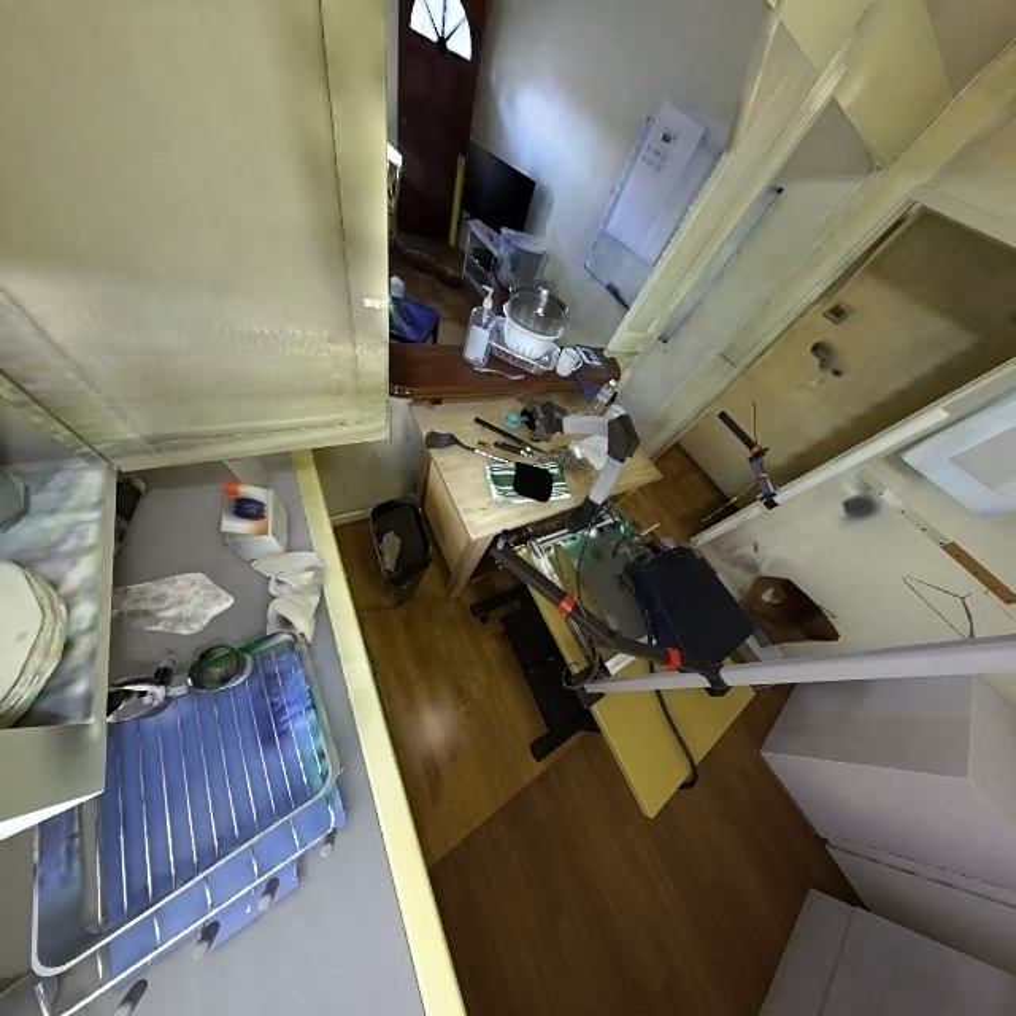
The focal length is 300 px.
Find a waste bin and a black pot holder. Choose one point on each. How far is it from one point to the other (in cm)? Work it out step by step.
Waste bin: pixel (400, 578), depth ≈ 122.2 cm
Black pot holder: pixel (531, 478), depth ≈ 115.3 cm
Gap across the image ≈ 66.5 cm
Depth gap = 122.2 - 115.3 = 6.9 cm
Total distance = √(gap across the image² + depth gap²) = √(66.5² + 6.9²) = 66.9 cm
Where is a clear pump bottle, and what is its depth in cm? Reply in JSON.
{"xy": [483, 315], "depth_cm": 105.9}
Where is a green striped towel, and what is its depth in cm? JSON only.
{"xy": [505, 475], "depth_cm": 113.0}
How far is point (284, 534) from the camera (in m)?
0.80
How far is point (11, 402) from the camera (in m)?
0.36
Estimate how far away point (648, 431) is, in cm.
276.1
